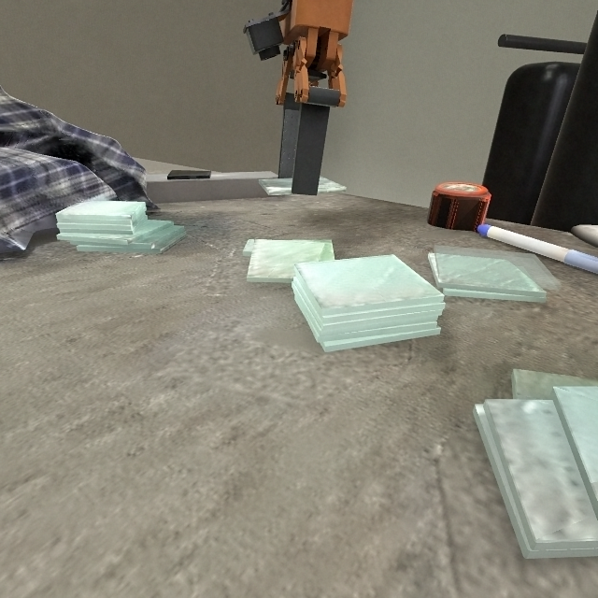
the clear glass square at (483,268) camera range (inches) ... 11
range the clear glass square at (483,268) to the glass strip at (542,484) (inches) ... 7
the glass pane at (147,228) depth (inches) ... 13
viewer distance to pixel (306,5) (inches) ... 10
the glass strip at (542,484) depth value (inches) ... 5
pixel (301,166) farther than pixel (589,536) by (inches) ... 8
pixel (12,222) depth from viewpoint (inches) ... 12
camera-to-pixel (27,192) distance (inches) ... 12
